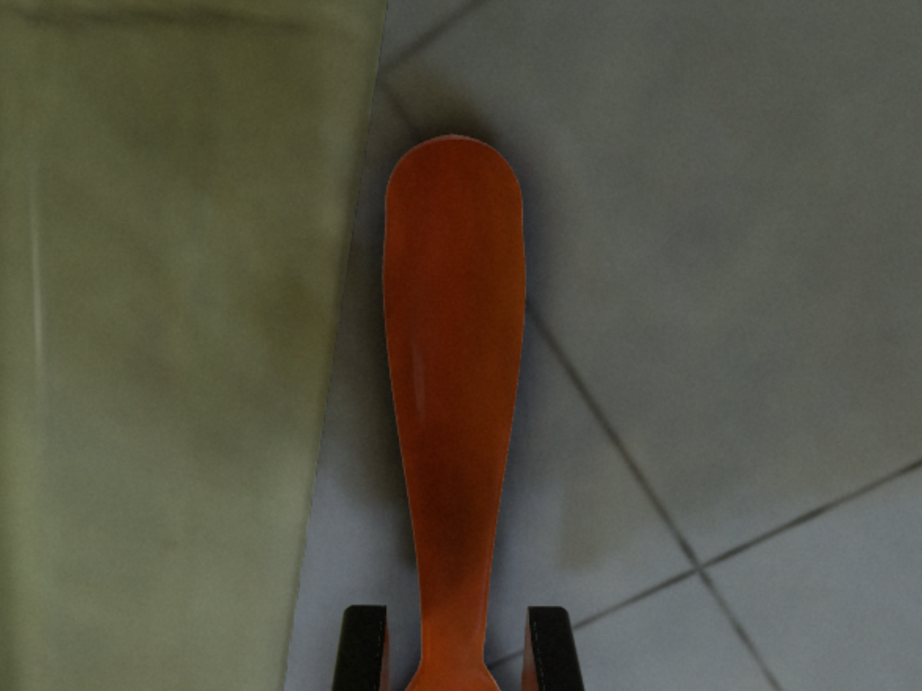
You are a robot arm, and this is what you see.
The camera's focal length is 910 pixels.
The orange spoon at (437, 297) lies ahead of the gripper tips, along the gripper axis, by 13 mm.
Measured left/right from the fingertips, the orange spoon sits 3 mm to the left.
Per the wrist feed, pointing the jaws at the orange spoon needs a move up.
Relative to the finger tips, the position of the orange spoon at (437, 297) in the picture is higher.
